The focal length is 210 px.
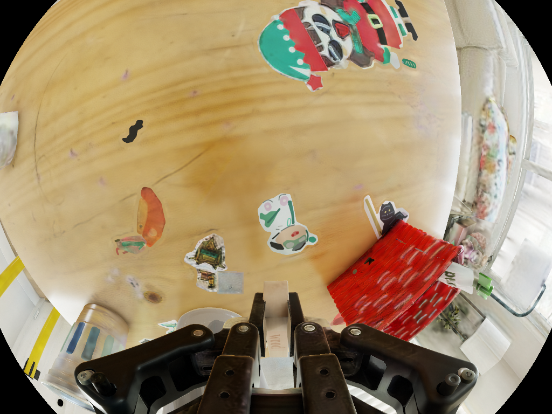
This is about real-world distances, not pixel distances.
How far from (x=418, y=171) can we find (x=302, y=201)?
14.0cm

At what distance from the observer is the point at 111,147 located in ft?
0.378

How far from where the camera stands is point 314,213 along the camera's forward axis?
17.6cm

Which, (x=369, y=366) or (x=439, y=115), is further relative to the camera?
(x=439, y=115)

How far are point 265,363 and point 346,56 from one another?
117.9 cm

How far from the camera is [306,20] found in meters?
0.109

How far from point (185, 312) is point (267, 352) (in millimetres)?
153

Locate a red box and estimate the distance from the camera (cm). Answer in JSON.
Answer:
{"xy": [400, 293], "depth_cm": 14.9}

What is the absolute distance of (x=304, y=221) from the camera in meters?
0.177

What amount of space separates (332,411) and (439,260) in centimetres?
16.8

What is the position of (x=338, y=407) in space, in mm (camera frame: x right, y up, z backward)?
(15, -47, -31)

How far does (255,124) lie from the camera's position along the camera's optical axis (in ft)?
0.448

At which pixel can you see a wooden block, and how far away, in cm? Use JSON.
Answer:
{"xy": [274, 313], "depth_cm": 9.9}

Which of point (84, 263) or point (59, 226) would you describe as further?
point (84, 263)

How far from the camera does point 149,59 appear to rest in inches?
3.87

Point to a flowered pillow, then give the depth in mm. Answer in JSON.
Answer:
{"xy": [498, 171], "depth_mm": 616}

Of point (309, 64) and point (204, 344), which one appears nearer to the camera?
point (204, 344)

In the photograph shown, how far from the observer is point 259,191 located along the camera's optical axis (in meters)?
0.157

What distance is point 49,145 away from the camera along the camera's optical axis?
0.094 m

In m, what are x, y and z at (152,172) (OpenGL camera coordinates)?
(-0.090, 0.025, -0.132)
